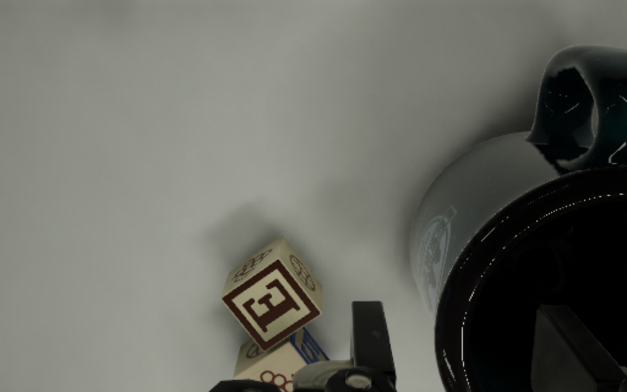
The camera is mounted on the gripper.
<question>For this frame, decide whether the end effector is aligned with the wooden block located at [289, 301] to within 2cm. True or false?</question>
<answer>False.</answer>
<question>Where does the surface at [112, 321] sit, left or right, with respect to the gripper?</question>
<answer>left</answer>
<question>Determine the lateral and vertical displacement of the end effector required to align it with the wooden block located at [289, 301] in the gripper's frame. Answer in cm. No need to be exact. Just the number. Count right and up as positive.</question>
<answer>-5, -3</answer>
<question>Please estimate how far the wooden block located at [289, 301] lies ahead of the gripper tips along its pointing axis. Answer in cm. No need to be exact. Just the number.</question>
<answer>10</answer>
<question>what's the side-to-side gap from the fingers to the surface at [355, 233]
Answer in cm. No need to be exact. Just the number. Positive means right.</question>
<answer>-2</answer>
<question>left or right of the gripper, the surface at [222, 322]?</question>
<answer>left</answer>
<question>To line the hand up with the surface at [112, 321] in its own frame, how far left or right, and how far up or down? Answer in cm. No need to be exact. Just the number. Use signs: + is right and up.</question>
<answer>-13, -6</answer>
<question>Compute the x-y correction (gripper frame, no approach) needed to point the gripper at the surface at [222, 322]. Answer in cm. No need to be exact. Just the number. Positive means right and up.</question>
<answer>-8, -6</answer>
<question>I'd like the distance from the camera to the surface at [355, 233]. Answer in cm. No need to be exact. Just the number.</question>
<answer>30</answer>
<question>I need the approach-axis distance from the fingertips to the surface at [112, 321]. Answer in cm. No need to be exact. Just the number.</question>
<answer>13</answer>
